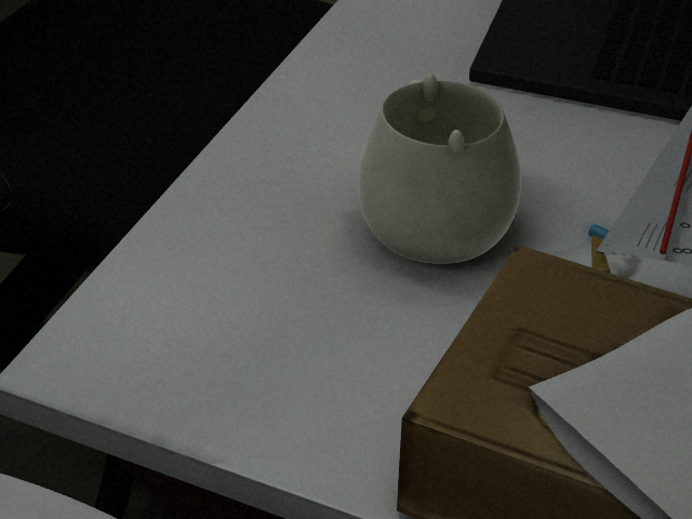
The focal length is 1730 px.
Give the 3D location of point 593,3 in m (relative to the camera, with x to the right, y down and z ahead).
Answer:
(0.215, -0.222, 1.502)

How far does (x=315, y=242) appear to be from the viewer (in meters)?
1.266

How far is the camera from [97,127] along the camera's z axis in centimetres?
178.1

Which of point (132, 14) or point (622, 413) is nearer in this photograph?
point (622, 413)

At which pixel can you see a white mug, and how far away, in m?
(425, 188), 1.201 m

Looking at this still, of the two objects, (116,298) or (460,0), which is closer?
(116,298)

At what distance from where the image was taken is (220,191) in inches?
51.62

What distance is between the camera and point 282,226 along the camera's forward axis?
1.280 m

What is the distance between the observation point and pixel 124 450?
3.686ft

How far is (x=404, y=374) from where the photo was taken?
3.807 feet

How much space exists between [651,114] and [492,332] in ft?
1.290

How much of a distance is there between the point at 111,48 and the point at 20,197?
286 mm

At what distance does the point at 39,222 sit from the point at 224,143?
362mm

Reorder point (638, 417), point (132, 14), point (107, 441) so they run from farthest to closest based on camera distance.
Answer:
point (132, 14) > point (107, 441) > point (638, 417)

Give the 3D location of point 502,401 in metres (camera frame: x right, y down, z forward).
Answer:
(0.093, 0.084, 1.024)

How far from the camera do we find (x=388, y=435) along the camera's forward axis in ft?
3.663

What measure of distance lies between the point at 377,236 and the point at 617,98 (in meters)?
0.266

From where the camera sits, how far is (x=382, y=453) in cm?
110.4
